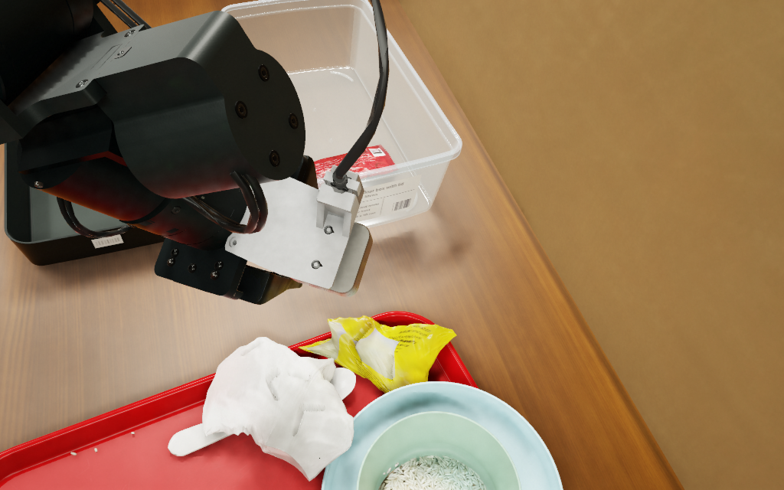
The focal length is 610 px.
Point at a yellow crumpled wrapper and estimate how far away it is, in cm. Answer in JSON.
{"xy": [354, 347], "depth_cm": 54.3}
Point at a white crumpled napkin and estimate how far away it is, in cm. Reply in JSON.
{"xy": [289, 383], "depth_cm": 49.9}
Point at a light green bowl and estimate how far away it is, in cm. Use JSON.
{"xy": [491, 465], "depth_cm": 47.5}
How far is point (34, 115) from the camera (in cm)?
24.7
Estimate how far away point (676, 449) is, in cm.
52.0
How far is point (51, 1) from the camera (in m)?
0.25
